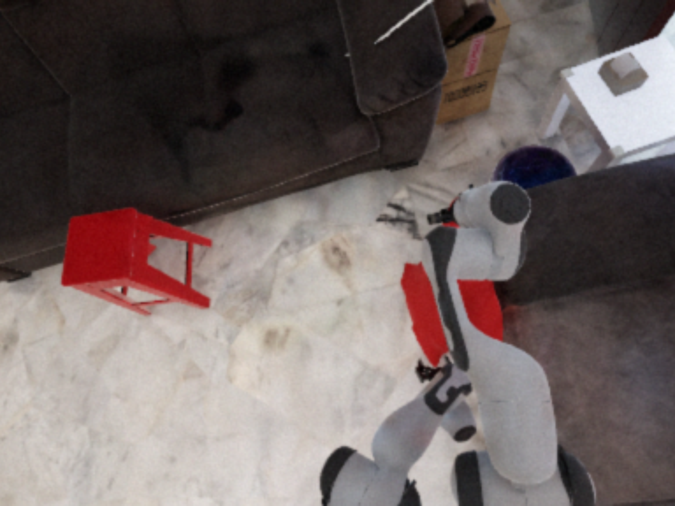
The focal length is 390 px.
Need depth of the white side table @ (649,118) from the camera. Round it. Reply in plain English. About 1.2 m.
How far is the brown cardboard box @ (464,99) located from the tissue box @ (621,69)? Round it. Reply in plain English. The distance is about 0.5 m.
does the brown cardboard box @ (464,99) sit closer to the lens than the red stool @ (106,243) does No
Along the viewing direction, how far away is pixel (649,408)? Round it. Reply in plain English. Somewhere near 0.9 m.
how far apart the white side table @ (649,118) and the red stool @ (106,243)
Round it. Reply in plain English. Close to 1.8 m.
Please determine how far apart pixel (654,123) and pixel (649,408) are. Round it. Reply in plain English. Somewhere around 0.9 m.
How far is it from pixel (343,406) over to pixel (428,480)? Round it. Reply in plain English. Roughly 0.4 m.
